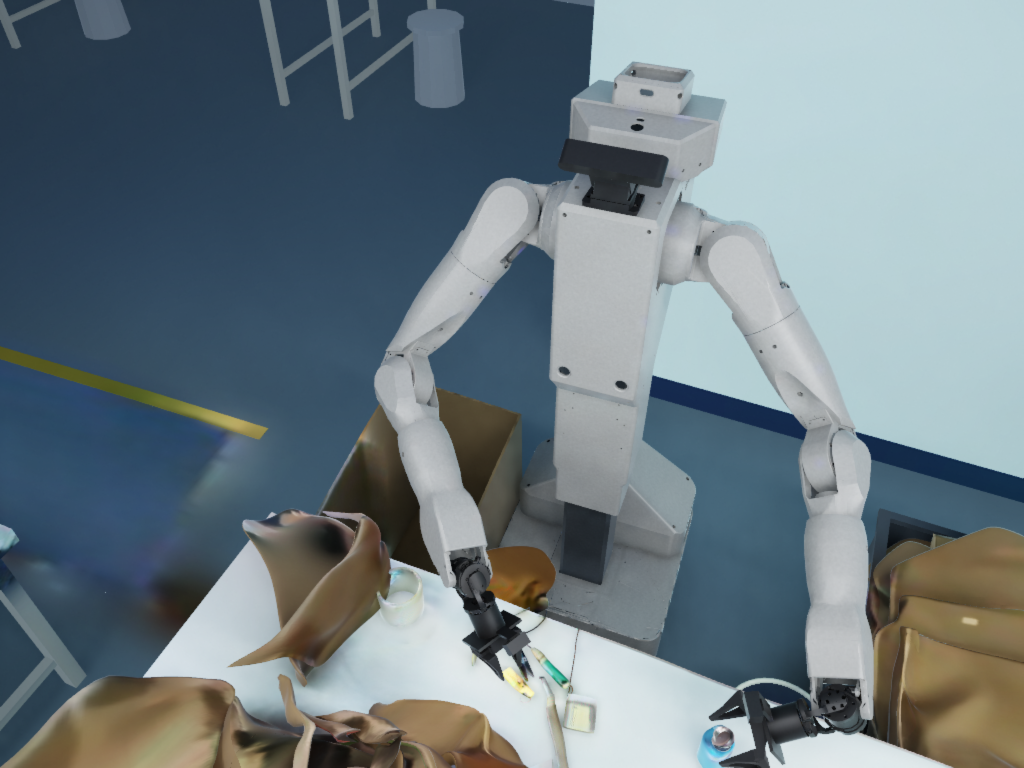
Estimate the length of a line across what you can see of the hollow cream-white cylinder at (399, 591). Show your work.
Real size: about 12.0 cm
Opposite edges: (397, 567), (402, 626)
Apparent size = sqrt((402 - 397)^2 + (626 - 567)^2) = 59 px
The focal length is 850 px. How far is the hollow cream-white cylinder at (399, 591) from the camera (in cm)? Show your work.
Depth = focal length * real size / apparent size = 850 * 12.0 / 59 = 172.9 cm
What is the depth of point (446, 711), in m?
1.509
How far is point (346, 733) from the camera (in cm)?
137.5
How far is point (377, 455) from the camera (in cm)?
241.4
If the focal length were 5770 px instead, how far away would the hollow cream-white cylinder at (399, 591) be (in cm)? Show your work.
Depth = focal length * real size / apparent size = 5770 * 12.0 / 59 = 1173.6 cm
